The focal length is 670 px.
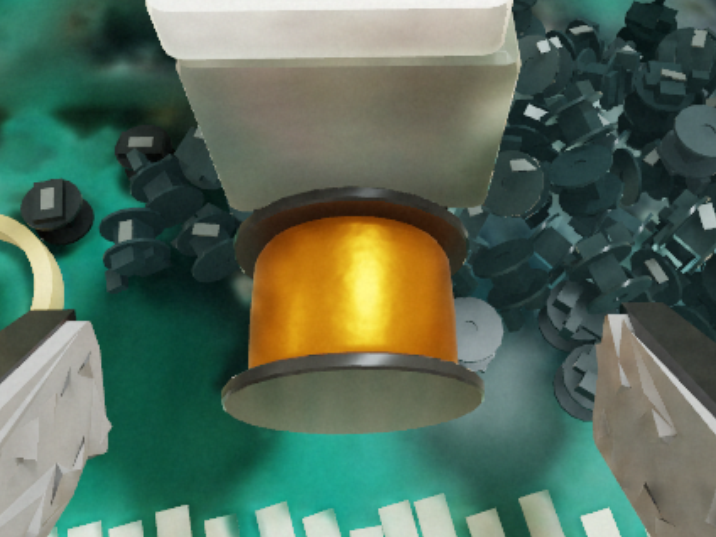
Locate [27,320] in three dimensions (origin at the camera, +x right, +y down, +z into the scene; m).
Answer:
(-0.032, 0.005, 0.067)

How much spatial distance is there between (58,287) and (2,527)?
11.90 inches

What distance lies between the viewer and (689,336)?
60 millimetres

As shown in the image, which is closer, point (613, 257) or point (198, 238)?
point (613, 257)

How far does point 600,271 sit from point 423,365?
0.809 feet

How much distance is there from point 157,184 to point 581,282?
0.213 metres

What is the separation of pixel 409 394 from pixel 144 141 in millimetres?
311

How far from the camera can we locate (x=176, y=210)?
343 mm

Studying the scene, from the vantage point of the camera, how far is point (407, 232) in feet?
0.235

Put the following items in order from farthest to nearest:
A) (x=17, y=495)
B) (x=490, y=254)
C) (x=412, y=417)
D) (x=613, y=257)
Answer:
(x=490, y=254) → (x=613, y=257) → (x=412, y=417) → (x=17, y=495)

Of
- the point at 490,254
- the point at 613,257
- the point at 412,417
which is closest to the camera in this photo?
the point at 412,417

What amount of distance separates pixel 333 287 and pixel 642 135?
1.128 ft

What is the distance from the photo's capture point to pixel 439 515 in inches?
11.30

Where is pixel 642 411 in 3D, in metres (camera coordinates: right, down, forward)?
(0.024, 0.012, 0.057)

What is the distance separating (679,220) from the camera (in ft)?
0.931

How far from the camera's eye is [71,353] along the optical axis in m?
0.064

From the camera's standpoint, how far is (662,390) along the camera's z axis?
0.178 ft

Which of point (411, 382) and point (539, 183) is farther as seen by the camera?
point (539, 183)

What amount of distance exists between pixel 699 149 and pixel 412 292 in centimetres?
28.7

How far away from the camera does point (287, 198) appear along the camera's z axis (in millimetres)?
71

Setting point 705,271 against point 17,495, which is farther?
point 705,271

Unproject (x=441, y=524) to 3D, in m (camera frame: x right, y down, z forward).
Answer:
(0.036, 0.107, 0.286)

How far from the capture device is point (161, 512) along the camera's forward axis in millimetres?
290
